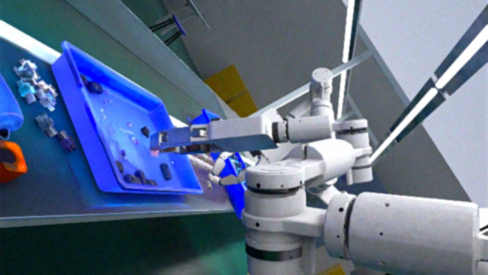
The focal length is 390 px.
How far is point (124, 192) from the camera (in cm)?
72.5
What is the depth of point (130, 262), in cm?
212.1
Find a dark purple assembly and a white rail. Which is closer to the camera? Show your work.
Dark purple assembly: pixel (67, 142), depth ≈ 61.7 cm
White rail: pixel (40, 52), depth ≈ 70.3 cm
Depths: 61.7 < 70.3
Closer to the camera: dark purple assembly
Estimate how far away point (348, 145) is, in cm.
73.1
